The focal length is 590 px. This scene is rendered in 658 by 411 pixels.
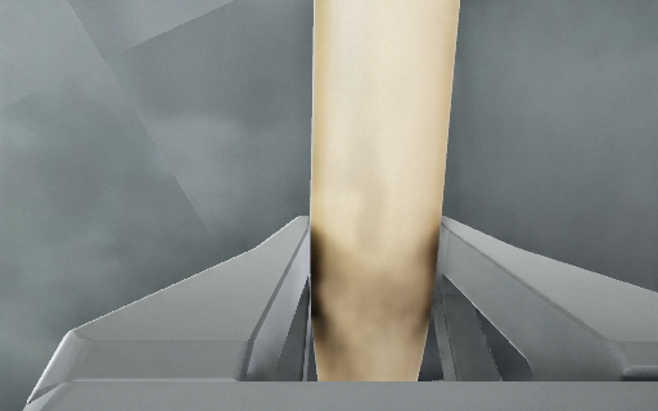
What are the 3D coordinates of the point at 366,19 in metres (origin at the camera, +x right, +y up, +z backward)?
(0.006, 0.031, -0.098)

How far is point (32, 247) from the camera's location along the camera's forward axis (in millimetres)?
159

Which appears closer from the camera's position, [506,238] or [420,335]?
[420,335]

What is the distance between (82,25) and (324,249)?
80 millimetres

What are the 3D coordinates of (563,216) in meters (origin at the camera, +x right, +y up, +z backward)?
(0.061, -0.003, -0.154)

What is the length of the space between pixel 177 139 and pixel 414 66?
0.071m

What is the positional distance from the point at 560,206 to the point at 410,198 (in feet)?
0.204

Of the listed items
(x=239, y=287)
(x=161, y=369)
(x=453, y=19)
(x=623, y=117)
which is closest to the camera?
(x=161, y=369)

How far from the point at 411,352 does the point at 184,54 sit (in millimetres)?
87

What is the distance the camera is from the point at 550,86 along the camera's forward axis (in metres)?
0.142

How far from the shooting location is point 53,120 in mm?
147

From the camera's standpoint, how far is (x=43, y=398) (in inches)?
1.98

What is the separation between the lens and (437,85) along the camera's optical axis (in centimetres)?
10.4

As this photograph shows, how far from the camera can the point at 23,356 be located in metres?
0.171

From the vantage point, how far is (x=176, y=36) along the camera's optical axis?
5.49 inches

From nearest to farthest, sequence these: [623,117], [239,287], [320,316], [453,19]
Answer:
[239,287] < [453,19] < [320,316] < [623,117]

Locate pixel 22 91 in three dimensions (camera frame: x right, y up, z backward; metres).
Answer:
(-0.075, 0.028, -0.144)

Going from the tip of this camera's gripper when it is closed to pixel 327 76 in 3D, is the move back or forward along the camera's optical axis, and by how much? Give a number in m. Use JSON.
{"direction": "back", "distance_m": 0.027}

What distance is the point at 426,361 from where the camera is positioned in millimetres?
170

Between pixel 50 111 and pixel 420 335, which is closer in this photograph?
pixel 420 335

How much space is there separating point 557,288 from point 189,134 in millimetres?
102

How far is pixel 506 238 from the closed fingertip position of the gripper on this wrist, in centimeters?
4.5

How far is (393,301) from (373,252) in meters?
0.012

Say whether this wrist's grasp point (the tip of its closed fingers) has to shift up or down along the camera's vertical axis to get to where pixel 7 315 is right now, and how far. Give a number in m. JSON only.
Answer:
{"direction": "down", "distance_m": 0.023}

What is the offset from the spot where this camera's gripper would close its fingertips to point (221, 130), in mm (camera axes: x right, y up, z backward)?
(-36, 27, -15)

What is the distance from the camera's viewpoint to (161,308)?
64mm

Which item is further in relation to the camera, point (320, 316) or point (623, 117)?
point (623, 117)
